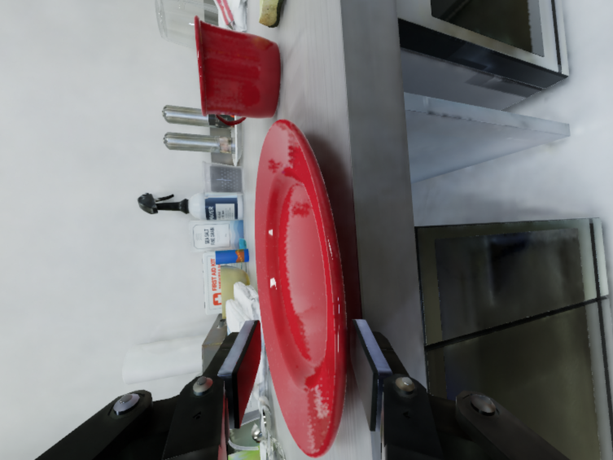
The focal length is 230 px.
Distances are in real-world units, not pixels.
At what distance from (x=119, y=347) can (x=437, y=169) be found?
1.04 metres

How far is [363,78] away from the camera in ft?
0.43

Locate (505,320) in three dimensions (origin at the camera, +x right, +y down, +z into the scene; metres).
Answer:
(0.195, 0.088, 0.227)

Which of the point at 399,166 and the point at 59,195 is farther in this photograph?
the point at 59,195

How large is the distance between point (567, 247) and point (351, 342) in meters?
0.33

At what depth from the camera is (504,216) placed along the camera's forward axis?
41.7 centimetres

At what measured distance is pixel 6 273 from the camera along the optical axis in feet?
2.21

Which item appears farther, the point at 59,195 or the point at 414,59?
the point at 59,195

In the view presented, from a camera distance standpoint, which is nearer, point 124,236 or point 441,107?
point 441,107

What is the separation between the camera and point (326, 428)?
0.380 feet

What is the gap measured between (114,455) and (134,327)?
918mm

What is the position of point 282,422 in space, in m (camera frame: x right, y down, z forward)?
(-0.033, 0.274, 0.334)

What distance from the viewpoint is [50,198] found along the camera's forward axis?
0.71m

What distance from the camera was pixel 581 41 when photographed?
0.32 metres

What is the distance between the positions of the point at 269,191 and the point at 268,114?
0.313 ft

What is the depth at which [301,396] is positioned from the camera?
0.18m

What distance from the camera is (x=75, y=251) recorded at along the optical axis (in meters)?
0.73
